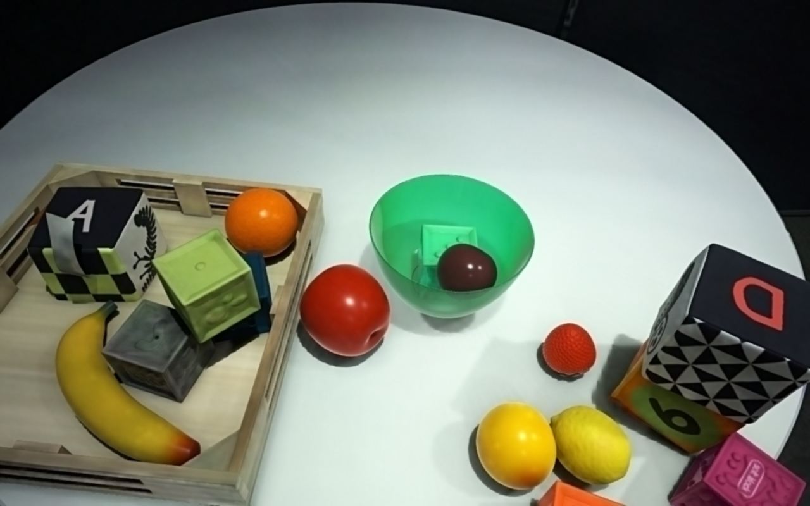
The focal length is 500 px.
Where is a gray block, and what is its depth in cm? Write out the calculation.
Pixel: (169, 347)
Edges: (122, 324), (194, 383)
Apparent size = √((194 − 122)² + (383 − 324)²) = 93 px
Actual size ≈ 7.5 cm
Distance = focal length × actual size ÷ apparent size = 500 × 7.5 ÷ 93 = 40.3 cm
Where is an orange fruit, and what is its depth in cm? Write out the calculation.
Pixel: (266, 222)
Edges: (225, 215), (298, 229)
Apparent size = √((298 − 225)² + (229 − 215)²) = 74 px
Actual size ≈ 7.0 cm
Distance = focal length × actual size ÷ apparent size = 500 × 7.0 ÷ 74 = 47.3 cm
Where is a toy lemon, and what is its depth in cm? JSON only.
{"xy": [602, 458], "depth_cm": 36.1}
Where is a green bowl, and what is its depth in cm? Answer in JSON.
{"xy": [402, 211], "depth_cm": 51.5}
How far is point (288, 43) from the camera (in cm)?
84.9
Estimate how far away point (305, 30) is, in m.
0.89
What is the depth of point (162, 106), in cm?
70.2
